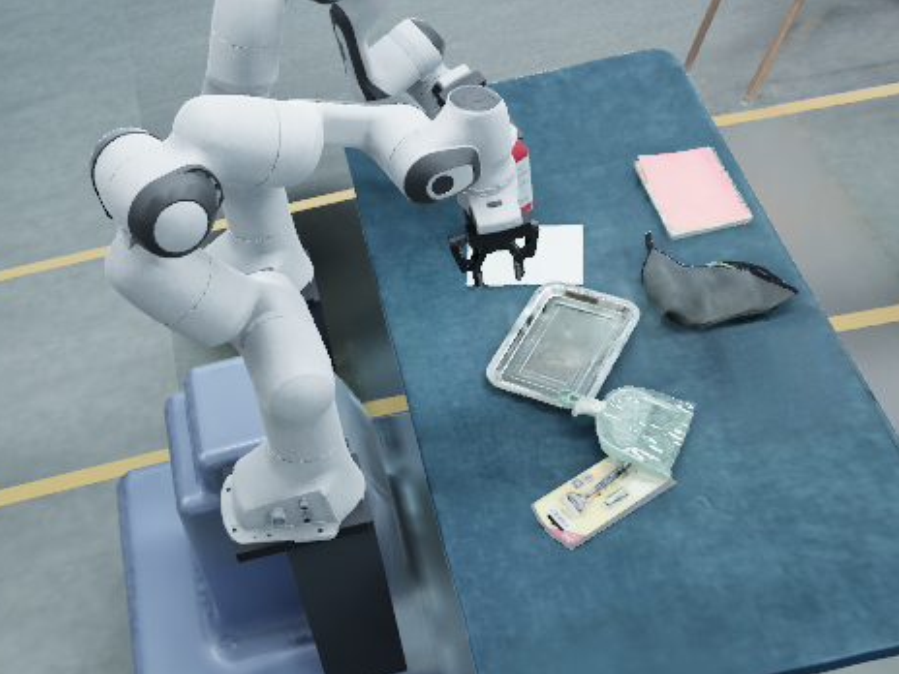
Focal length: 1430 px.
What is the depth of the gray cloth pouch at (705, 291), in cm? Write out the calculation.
Physical span: about 23.0 cm
Edge pixels: (641, 272), (772, 311)
Span in the image = sqrt((772 - 641)^2 + (311 - 272)^2) = 137 px
Depth = focal length * physical span / span in the image = 1430 * 23.0 / 137 = 240.1 cm
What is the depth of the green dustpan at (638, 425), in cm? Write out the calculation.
Physical span: about 20.4 cm
Edge pixels: (558, 399), (683, 440)
Span in the image = sqrt((683 - 558)^2 + (440 - 399)^2) = 132 px
Depth = focal length * physical span / span in the image = 1430 * 20.4 / 132 = 221.0 cm
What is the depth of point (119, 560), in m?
3.109
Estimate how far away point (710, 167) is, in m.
2.652
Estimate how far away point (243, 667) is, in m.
2.540
